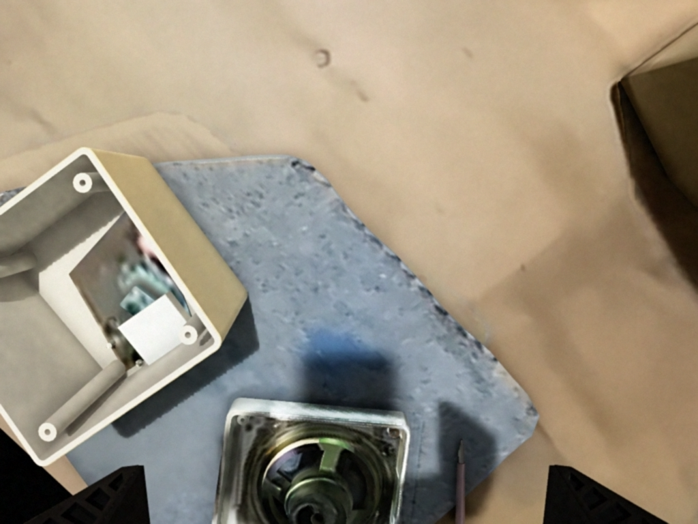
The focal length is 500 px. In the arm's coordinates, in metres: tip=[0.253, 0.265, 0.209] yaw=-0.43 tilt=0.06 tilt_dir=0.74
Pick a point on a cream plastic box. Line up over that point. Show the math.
Cream plastic box: pixel (81, 193)
Spot straight below the gripper: (341, 306)
Gap right in the image ≈ -0.123 m
Gap up in the image ≈ 0.061 m
Image right, in the arm's axes = (cos(yaw), sin(yaw)) = (cos(-0.43), sin(-0.43)) = (0.909, -0.417)
Image up, in the arm's axes = (-sin(yaw), cos(yaw)) = (0.417, 0.909)
Move = gap right × image right + gap up × image up = -0.123 × (0.909, -0.417) + 0.061 × (0.417, 0.909) = (-0.086, 0.107) m
Goal = tip + move = (0.253, 0.265) + (-0.086, 0.107) = (0.167, 0.372) m
Distance to move = √((-0.086)² + 0.107²) = 0.137 m
Lined up before the move (within 0.02 m)? 0.137 ≥ 0.02, so no
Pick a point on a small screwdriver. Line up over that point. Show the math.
Small screwdriver: pixel (459, 516)
Spot straight below the gripper: (341, 306)
Gap right in the image ≈ 0.067 m
Gap up in the image ≈ -0.124 m
Image right, in the arm's axes = (cos(yaw), sin(yaw)) = (cos(-0.43), sin(-0.43)) = (0.909, -0.417)
Image up, in the arm's axes = (-sin(yaw), cos(yaw)) = (0.417, 0.909)
Move = gap right × image right + gap up × image up = 0.067 × (0.909, -0.417) + (-0.124) × (0.417, 0.909) = (0.009, -0.141) m
Goal = tip + move = (0.253, 0.265) + (0.009, -0.141) = (0.262, 0.124) m
Distance to move = √(0.009² + (-0.141)²) = 0.141 m
Lined up before the move (within 0.02 m)? 0.141 ≥ 0.02, so no
